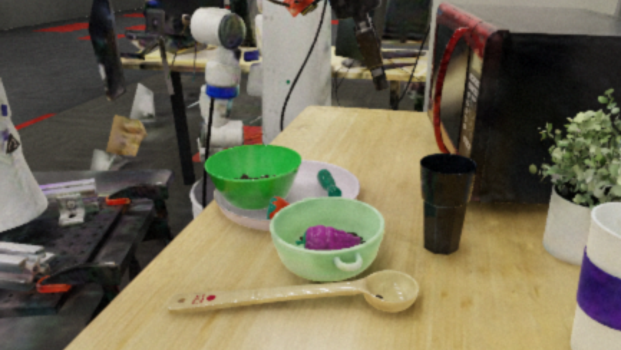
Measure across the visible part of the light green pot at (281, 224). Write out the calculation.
Physical size ≈ 14.2 cm
Opposite edges: (272, 238), (382, 238)
Size in pixels = 382 - 272 = 110 px
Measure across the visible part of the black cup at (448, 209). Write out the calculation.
Physical size ≈ 14.5 cm
Opposite edges: (448, 153), (448, 255)
Size in pixels = 255 - 153 = 102 px
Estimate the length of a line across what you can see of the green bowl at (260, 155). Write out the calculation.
Physical size ≈ 13.6 cm
Opposite edges: (209, 177), (296, 177)
Size in pixels = 296 - 209 = 87 px
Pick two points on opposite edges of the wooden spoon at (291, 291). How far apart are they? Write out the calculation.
Physical size ≈ 28.1 cm
Opposite edges: (187, 293), (418, 290)
Size in pixels = √((418 - 187)² + (293 - 290)²) = 231 px
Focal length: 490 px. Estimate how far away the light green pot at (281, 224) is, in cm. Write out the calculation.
Depth = focal length · physical size / size in pixels = 490 · 14.2 / 110 = 63.3 cm
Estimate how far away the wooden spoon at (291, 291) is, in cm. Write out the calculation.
Depth = focal length · physical size / size in pixels = 490 · 28.1 / 231 = 59.6 cm
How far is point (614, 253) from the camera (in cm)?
43.7
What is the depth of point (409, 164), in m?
1.00
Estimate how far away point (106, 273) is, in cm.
64.0
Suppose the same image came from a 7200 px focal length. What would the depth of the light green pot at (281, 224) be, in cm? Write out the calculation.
Depth = focal length · physical size / size in pixels = 7200 · 14.2 / 110 = 929.5 cm
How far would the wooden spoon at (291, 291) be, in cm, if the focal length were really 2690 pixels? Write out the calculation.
Depth = focal length · physical size / size in pixels = 2690 · 28.1 / 231 = 327.2 cm
